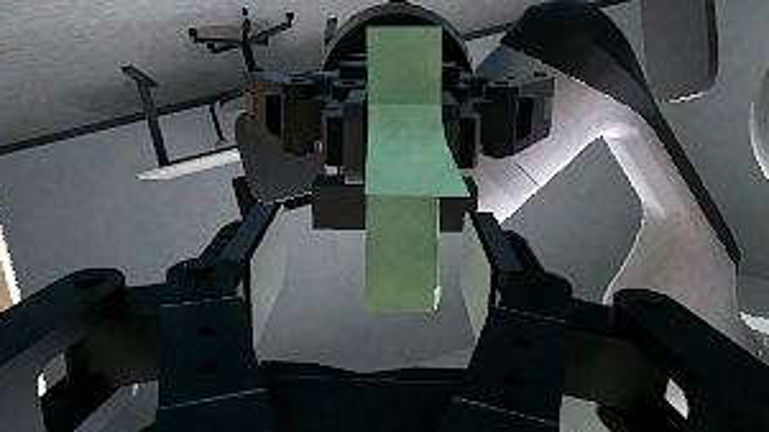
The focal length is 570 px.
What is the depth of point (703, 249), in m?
0.417
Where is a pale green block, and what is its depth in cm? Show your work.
Pixel: (392, 249)
Edge pixels: (365, 253), (439, 253)
Size in the image = 439 - 365 = 74 px
True size ~ 2.0 cm
Depth = focal length * true size / size in the image = 570 * 2.0 / 74 = 15.4 cm
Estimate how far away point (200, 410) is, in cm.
6.2
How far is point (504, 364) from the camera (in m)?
0.076
